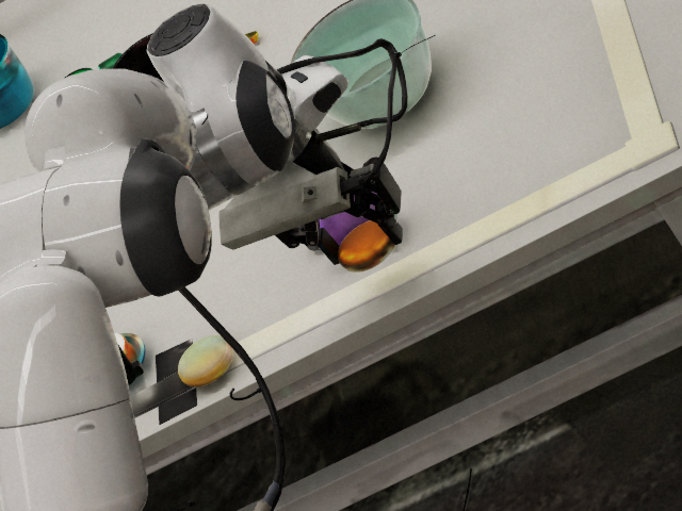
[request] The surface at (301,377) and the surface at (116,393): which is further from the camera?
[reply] surface at (301,377)
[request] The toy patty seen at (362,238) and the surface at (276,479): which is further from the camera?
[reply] toy patty seen at (362,238)
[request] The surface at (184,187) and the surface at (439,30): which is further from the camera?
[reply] surface at (439,30)
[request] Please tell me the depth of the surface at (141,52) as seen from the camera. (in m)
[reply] 3.06
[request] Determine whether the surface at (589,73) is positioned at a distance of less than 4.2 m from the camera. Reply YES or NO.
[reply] YES.
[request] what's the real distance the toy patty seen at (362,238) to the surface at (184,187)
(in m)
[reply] 0.67
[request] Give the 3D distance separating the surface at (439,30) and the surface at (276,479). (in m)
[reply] 0.80
